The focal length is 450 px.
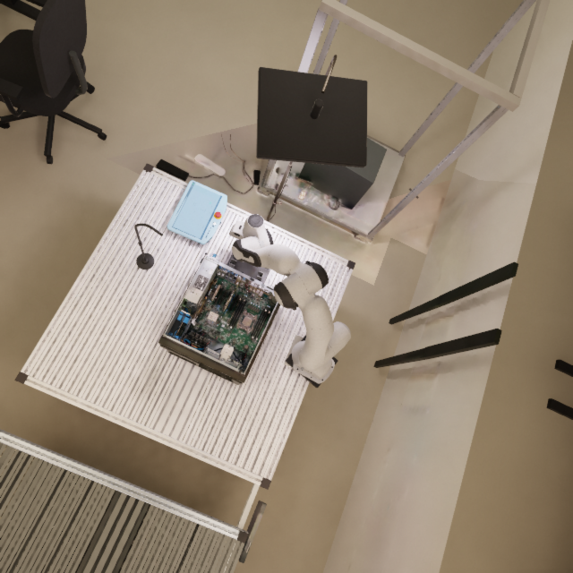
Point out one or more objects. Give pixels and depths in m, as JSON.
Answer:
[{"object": "open computer case", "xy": [231, 363], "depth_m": 2.067}, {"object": "teach pendant", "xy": [197, 226], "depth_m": 2.270}]

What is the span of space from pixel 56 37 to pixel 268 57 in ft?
5.722

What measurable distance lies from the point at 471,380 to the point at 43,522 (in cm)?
191.4

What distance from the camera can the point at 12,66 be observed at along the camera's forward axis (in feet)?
8.327

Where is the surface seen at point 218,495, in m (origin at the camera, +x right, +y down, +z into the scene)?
(-0.397, 1.211, 2.629)

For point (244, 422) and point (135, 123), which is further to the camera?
point (135, 123)

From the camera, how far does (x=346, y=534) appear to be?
2565mm

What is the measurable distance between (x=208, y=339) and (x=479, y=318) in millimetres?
1320

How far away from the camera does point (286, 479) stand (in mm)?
2729

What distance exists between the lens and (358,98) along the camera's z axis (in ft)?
5.511

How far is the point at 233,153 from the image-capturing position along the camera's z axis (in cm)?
321.9

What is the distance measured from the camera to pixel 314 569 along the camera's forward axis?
263.3 cm

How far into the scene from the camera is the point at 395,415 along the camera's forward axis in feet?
8.678

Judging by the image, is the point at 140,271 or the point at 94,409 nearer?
the point at 94,409

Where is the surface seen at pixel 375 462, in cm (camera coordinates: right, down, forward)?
(51.4, 101.6, 262.1)

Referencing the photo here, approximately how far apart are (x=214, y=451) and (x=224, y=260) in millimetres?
912

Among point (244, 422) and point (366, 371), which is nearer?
point (244, 422)

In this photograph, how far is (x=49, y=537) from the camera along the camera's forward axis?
1.838 meters
